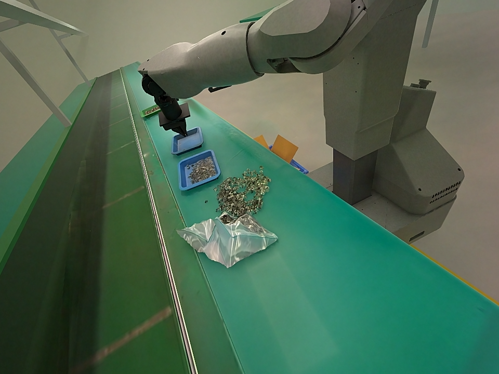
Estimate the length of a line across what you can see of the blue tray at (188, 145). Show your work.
Real size ≈ 11.8 cm
Edges: (171, 147), (202, 135)
Apparent size = √((202 - 171)² + (147 - 135)²) = 33 px
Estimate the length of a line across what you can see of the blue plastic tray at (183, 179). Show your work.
Real size ≈ 11.8 cm
Edges: (178, 177), (217, 162)
Apparent size = √((217 - 178)² + (177 - 162)²) = 42 px
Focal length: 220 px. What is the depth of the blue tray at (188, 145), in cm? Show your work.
Depth = focal length · real size / apparent size = 220 · 11.8 / 33 = 78.7 cm
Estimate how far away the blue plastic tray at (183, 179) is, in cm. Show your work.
Depth = focal length · real size / apparent size = 220 · 11.8 / 42 = 61.8 cm
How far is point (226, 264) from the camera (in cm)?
37.5
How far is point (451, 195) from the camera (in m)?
0.849
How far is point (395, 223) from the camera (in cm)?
86.4
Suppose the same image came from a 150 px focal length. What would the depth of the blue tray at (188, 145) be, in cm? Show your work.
Depth = focal length · real size / apparent size = 150 · 11.8 / 33 = 53.6 cm
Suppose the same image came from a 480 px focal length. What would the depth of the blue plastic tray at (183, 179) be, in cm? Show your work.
Depth = focal length · real size / apparent size = 480 · 11.8 / 42 = 134.9 cm
